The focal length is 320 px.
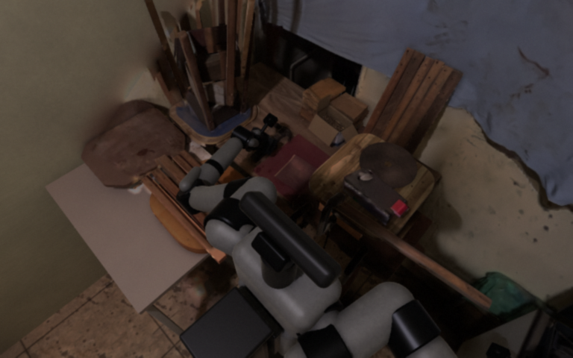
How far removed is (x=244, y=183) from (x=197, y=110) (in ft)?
2.42

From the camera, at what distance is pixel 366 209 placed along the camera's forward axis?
918mm

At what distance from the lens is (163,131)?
132.6cm

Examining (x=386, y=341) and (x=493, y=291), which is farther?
(x=493, y=291)

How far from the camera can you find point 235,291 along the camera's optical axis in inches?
23.83

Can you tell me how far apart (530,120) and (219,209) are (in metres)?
0.84

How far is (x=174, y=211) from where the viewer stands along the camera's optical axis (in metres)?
1.12

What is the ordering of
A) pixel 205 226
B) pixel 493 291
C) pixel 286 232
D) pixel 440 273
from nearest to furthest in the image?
pixel 286 232
pixel 205 226
pixel 440 273
pixel 493 291

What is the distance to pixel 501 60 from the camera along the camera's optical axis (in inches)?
34.45

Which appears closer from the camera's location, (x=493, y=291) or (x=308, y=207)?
(x=308, y=207)

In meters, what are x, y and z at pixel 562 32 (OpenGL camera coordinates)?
(0.608, 0.323, -0.717)

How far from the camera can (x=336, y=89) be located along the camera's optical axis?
135.8 centimetres

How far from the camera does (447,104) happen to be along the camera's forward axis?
1.10 meters

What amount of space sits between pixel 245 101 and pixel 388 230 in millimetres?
792

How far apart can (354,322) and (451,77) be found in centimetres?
84.7

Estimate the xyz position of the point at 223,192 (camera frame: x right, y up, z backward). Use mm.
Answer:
(-147, -32, -758)

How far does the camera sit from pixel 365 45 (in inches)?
46.89
